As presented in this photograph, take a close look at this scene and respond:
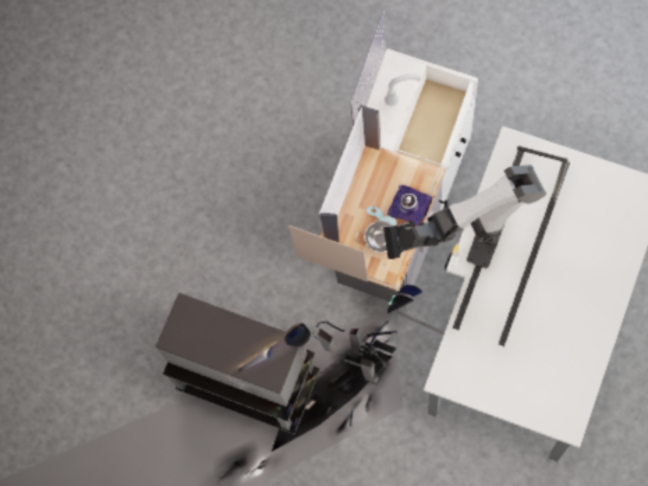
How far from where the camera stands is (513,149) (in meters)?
4.338

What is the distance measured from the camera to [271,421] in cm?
462.1

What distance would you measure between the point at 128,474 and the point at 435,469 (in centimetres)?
99.6

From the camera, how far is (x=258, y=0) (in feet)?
16.728

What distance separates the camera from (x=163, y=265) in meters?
4.842

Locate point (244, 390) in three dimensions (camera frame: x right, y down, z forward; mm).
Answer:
(-244, 454, 4386)

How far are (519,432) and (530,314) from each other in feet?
1.914

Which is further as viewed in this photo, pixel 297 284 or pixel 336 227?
pixel 297 284

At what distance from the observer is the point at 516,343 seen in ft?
13.684

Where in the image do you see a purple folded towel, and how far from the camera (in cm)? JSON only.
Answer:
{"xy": [414, 215], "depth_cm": 427.5}

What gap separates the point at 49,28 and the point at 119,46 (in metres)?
0.268

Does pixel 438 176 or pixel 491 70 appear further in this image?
pixel 491 70

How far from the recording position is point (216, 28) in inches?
199.91

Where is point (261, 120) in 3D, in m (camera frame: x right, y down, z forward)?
(-0.218, -0.427, 4.969)

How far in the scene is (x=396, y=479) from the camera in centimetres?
459.4

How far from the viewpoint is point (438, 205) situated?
4.562m

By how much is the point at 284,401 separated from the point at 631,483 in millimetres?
1158

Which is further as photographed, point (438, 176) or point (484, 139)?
point (484, 139)
